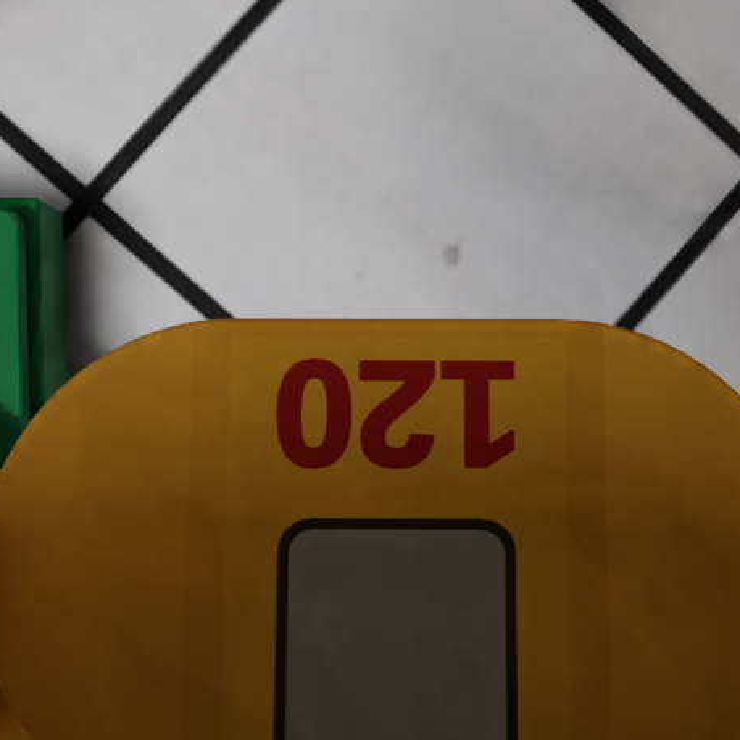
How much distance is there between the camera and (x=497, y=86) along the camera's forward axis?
0.713ft

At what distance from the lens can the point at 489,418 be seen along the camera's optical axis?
81 millimetres

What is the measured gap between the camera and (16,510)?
8.1 cm

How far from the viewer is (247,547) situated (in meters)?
0.080

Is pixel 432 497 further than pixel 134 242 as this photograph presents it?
No

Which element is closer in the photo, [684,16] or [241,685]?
[241,685]

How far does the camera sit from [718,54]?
8.65 inches

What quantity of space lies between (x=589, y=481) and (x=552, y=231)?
14.5 centimetres

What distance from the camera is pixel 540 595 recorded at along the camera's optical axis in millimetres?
79

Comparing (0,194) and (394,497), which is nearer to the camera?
(394,497)

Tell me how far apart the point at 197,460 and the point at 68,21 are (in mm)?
160

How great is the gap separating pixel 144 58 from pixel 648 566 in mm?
169

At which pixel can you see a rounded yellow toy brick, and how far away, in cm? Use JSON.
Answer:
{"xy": [524, 685], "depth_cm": 7.8}

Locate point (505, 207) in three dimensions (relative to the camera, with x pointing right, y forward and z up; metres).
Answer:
(0.028, 0.218, 0.034)

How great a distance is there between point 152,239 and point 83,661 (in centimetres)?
14.5

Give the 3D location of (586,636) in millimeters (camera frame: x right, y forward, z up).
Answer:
(16, 79, -20)

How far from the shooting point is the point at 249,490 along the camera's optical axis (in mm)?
80

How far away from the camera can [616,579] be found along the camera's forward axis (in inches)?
3.11
